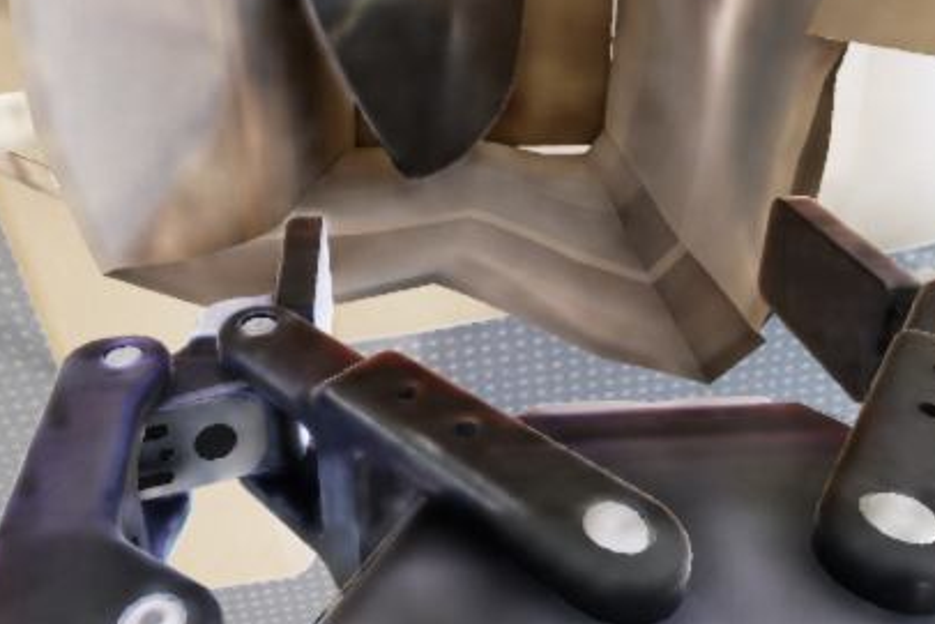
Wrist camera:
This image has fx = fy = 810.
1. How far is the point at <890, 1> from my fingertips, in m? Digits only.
0.10
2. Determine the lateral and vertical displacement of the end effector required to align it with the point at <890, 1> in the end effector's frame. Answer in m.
0.09 right / 0.04 up
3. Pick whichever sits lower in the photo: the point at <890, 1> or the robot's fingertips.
the robot's fingertips
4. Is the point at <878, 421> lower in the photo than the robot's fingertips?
yes
